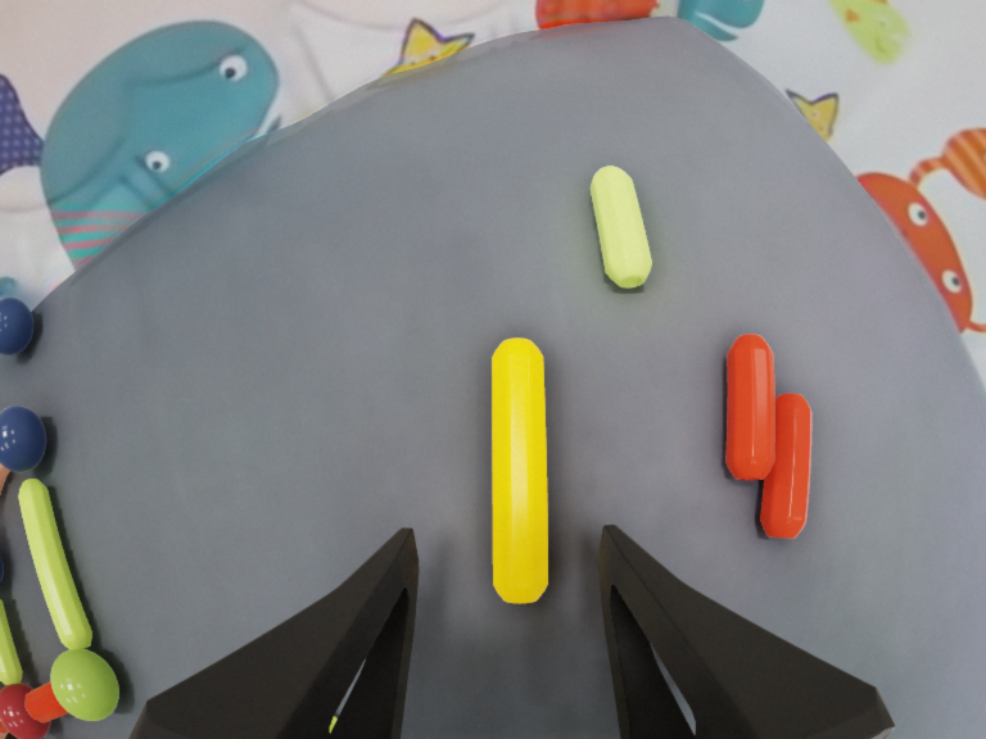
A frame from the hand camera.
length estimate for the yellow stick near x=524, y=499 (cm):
8.7
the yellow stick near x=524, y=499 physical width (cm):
1.8
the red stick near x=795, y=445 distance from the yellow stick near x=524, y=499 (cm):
10.0
